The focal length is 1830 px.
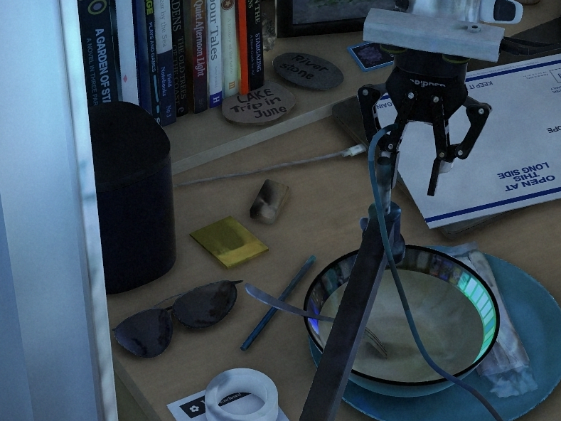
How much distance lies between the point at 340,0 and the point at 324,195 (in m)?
0.290

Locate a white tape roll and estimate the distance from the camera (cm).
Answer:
(217, 388), 182.7 cm

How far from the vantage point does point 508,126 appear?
2128 millimetres

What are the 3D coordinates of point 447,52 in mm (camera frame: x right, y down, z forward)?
(161, -152, 1761)

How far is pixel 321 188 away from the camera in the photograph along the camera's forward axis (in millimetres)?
2085

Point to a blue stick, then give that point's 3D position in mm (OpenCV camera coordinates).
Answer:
[303, 270], at (25, 65, 1977)

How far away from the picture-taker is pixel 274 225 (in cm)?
204.0

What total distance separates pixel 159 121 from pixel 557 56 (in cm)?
49.5

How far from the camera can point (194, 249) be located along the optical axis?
2012 millimetres

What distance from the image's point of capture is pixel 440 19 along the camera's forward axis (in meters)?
1.780

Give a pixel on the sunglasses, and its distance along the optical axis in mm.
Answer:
(134, 335), 1892 mm

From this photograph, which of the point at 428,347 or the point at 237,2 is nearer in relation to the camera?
the point at 428,347

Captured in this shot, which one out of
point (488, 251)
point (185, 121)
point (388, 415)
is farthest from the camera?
point (185, 121)

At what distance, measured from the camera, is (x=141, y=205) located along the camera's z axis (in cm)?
189.4

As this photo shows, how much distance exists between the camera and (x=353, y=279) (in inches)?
52.49

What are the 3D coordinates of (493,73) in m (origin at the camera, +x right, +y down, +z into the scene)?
(0.257, -0.165, 2.205)

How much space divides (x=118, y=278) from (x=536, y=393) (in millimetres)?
456

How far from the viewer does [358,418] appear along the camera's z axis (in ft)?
6.007

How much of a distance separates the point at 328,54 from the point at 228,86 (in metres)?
0.150

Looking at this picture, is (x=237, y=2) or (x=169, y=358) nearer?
(x=169, y=358)
